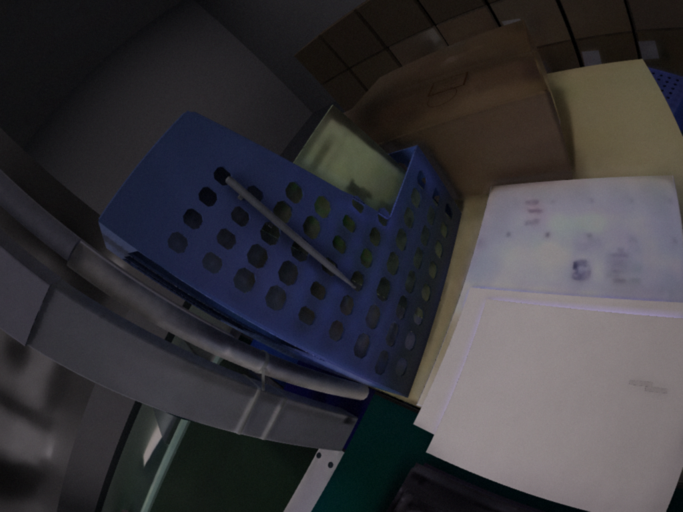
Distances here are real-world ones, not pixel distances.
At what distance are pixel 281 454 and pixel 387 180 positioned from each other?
0.386 m

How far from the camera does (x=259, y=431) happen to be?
0.782ft

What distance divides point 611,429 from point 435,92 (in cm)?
42.8

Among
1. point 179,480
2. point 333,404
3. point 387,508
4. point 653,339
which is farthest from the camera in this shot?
point 179,480

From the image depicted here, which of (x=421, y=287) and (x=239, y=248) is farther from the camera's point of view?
(x=421, y=287)

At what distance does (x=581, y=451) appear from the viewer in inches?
5.29

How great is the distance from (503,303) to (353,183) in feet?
0.575

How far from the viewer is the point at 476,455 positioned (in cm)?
18.6

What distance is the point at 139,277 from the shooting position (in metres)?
0.840

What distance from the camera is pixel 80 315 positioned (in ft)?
0.473

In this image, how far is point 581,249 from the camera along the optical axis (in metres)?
0.220

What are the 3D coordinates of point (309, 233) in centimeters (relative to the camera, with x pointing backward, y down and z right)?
(-23.1, -1.7, -2.5)

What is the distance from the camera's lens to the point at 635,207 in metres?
0.192

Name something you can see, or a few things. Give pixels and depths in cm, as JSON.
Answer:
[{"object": "blue plastic basket", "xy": [167, 177], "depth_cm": 14.9}, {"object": "grey frame post", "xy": [250, 410], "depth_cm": 23.2}, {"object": "white paper sheets", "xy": [552, 367], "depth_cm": 18.7}, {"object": "thin rod", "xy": [282, 224], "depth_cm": 19.7}]

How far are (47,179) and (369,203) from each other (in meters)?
1.013

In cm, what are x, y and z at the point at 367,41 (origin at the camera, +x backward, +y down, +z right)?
(-127.4, -108.9, 13.3)

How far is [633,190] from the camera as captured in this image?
0.654 ft

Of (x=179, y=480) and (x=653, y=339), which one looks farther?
(x=179, y=480)
